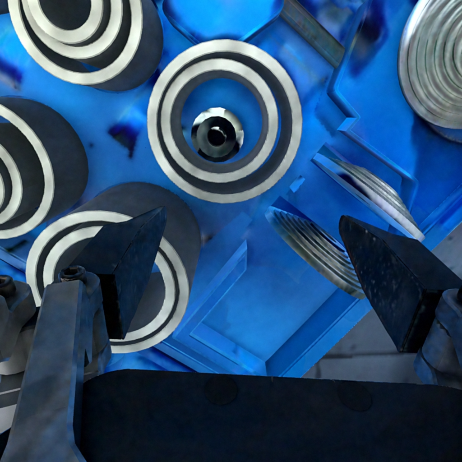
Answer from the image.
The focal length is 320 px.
- How wide does the hand have to open to take the press sleeve @ (173,129) (mm)? Tell me briefly.
- 65 mm or so.
- What's the actual width across the small round metal fitting (mm)? Answer in a sentence.
- I'd put it at 34 mm.
- What distance separates the small round metal fitting from the camera (mm)? Answer in a sentence.
- It's roughly 202 mm from the lens.
- what is distance of the stepped press disc @ (359,178) to the camera
(in mm) Answer in a sentence.
- It's about 175 mm away.
